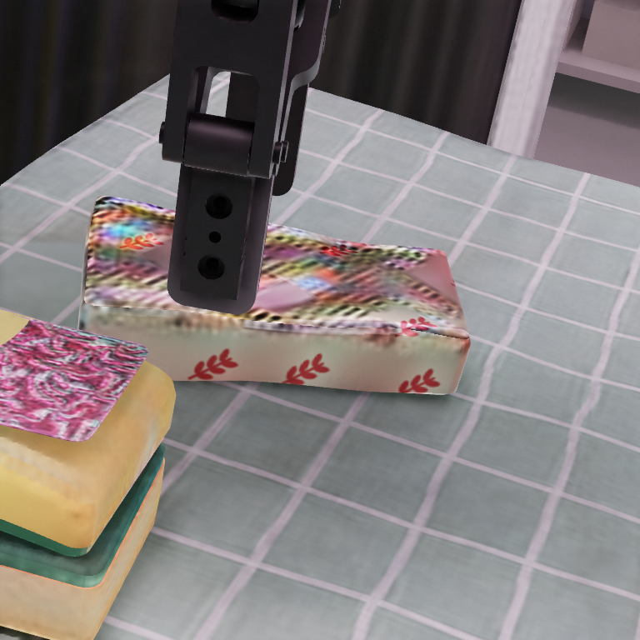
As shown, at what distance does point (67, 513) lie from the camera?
0.397m

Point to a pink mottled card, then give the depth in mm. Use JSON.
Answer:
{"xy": [38, 369], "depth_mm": 425}

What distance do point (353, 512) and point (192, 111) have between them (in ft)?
0.620

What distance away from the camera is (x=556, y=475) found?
21.42 inches

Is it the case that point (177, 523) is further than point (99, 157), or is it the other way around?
point (99, 157)

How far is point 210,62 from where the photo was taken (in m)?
0.336

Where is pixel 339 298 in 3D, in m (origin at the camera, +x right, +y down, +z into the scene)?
(0.007, -0.008, 0.574)

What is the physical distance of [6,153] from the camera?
0.894 metres

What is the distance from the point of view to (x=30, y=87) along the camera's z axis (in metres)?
0.879

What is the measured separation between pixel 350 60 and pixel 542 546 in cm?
45.2

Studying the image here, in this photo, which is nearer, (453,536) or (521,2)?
(453,536)

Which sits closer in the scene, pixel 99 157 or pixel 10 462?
pixel 10 462

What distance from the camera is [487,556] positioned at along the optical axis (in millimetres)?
494

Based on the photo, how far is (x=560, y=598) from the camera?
0.480m

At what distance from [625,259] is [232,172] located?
0.410 meters

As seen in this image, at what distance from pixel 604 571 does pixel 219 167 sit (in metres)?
0.218

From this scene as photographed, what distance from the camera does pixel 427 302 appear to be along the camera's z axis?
0.586 metres

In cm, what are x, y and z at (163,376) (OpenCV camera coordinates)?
(-4.4, 1.6, 44.7)
